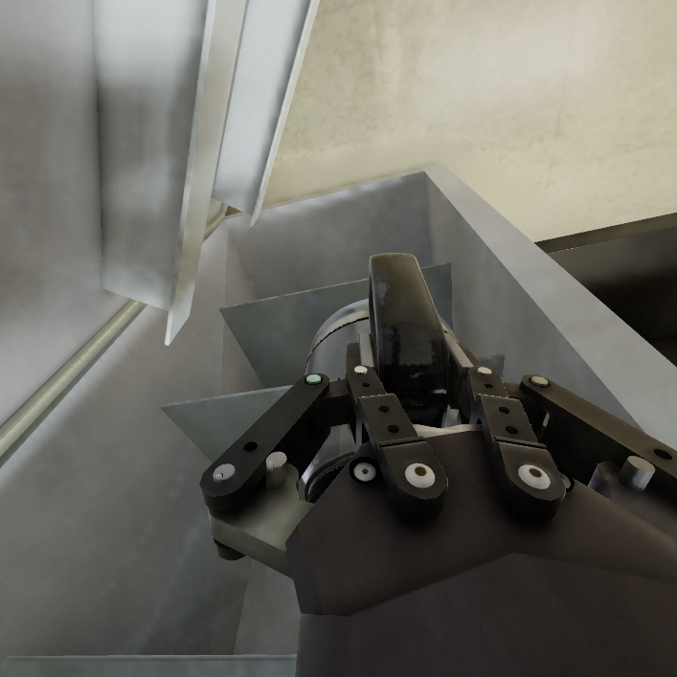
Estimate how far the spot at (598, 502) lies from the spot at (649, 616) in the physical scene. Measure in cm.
Just about 4.8 cm.
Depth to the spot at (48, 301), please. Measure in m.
0.249 m or so.
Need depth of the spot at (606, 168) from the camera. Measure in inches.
It's roughly 23.6 in from the lens.
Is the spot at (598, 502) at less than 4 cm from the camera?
No.
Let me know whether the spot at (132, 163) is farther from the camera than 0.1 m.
Yes.
